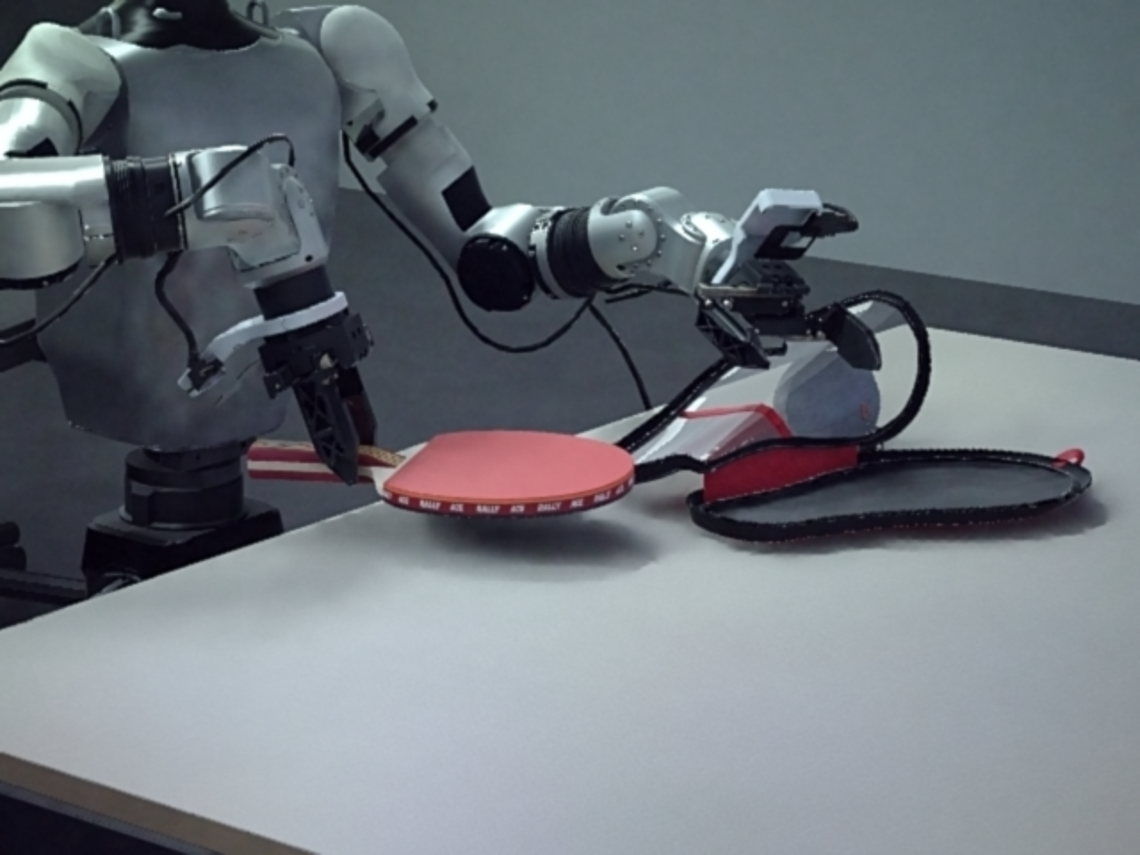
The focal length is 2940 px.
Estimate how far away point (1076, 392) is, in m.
2.28
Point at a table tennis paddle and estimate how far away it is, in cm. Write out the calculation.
Pixel: (604, 474)
Endpoints: (358, 474), (633, 474)
Size in pixels = 633 - 358 = 275 px
Physical size ≈ 18.1 cm
Depth = focal length · physical size / size in pixels = 2940 · 18.1 / 275 = 193.5 cm
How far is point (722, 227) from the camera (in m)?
2.09
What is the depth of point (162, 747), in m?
1.50
